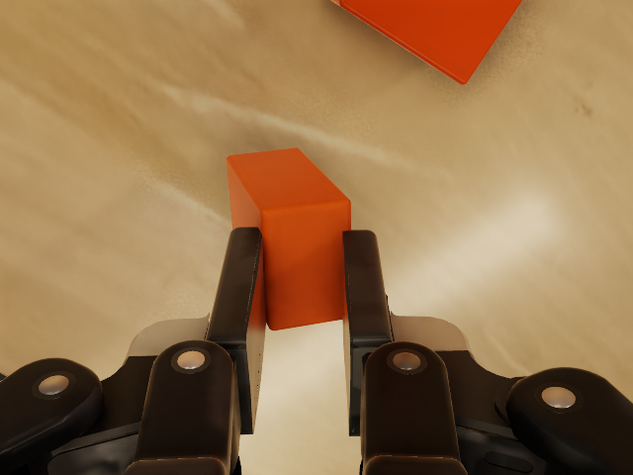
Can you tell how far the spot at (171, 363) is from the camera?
4.0 inches
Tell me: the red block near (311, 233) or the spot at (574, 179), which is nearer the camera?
the red block near (311, 233)
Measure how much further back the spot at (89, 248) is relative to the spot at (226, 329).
3.1 inches
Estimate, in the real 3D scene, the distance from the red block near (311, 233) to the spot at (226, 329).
1.3 inches
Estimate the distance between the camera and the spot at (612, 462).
3.5 inches
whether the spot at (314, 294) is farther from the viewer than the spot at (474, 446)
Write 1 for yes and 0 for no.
1
